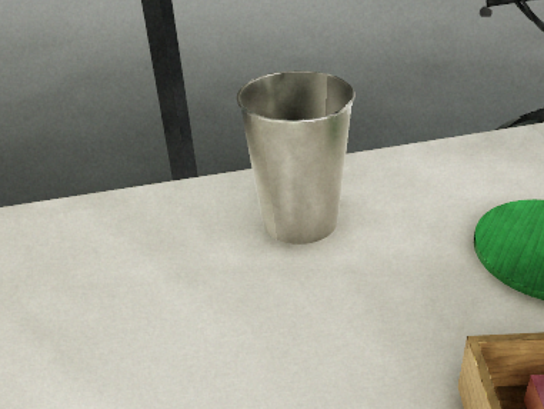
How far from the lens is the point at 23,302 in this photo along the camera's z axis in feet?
1.082

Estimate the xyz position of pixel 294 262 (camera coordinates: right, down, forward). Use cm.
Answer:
(1.3, 3.2, 34.3)

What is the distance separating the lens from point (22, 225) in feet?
1.266

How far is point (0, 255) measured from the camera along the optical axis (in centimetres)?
36.3

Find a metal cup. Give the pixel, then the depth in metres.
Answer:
(304, 153), 0.313 metres

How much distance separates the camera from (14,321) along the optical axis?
0.319 meters

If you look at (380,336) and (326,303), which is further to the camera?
(326,303)

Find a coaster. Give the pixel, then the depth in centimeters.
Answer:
[541, 235], 34.1 centimeters

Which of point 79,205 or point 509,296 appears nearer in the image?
point 509,296

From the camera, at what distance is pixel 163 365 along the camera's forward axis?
289mm

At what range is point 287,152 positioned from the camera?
0.313 m

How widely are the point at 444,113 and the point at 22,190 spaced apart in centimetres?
136.3

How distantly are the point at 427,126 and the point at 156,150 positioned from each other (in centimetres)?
88.6

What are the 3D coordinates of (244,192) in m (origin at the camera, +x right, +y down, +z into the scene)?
(-0.017, -0.008, 0.402)

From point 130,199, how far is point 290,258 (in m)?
0.118

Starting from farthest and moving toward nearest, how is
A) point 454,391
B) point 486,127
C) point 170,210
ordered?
point 486,127 → point 170,210 → point 454,391

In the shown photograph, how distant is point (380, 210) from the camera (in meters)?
0.377

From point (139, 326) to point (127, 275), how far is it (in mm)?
41

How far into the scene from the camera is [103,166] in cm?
195.1
